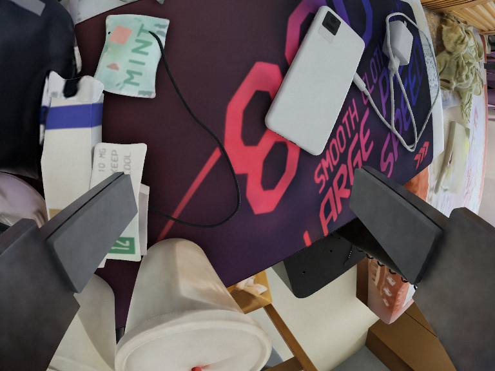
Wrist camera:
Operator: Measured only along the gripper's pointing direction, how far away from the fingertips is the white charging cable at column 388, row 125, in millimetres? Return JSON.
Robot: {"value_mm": 187}
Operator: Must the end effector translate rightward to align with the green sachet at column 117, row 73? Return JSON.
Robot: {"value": false}
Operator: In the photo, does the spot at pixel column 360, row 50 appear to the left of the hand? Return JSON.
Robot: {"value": false}
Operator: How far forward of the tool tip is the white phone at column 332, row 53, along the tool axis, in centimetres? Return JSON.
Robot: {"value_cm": 15.3}
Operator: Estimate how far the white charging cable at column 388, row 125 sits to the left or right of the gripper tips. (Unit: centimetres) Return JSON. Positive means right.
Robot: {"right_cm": 19.7}
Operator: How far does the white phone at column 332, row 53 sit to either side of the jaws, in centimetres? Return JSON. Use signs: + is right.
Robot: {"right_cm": 9.3}
